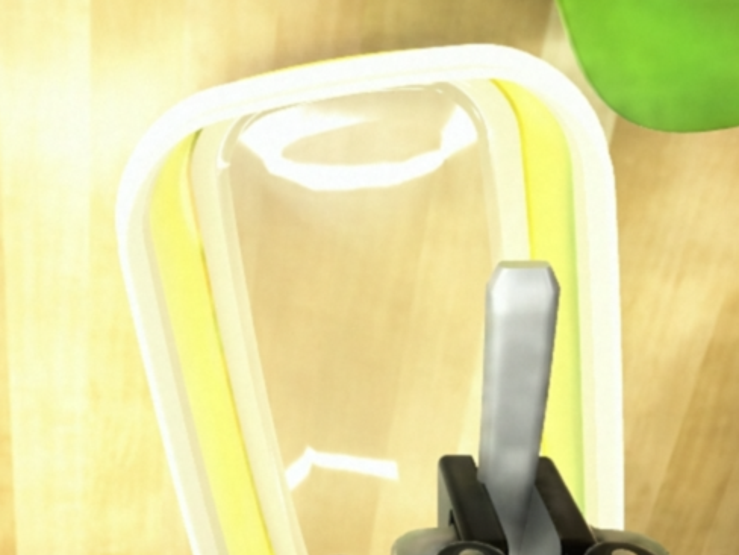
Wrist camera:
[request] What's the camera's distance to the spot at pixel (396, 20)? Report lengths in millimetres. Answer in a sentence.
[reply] From the lens, the spot at pixel (396, 20) is about 228 millimetres away.
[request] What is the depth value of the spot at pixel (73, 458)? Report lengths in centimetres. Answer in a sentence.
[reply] The estimated depth of the spot at pixel (73, 458) from the camera is 28 centimetres.
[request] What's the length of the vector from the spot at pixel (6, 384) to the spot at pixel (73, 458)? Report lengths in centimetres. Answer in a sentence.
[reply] The distance of the spot at pixel (6, 384) from the spot at pixel (73, 458) is about 4 centimetres.
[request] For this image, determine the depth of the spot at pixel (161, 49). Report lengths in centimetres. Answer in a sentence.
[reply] Along the camera's viewing axis, the spot at pixel (161, 49) is 23 centimetres out.
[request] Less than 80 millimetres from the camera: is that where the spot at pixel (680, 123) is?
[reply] No
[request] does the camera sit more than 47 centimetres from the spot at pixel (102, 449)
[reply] No
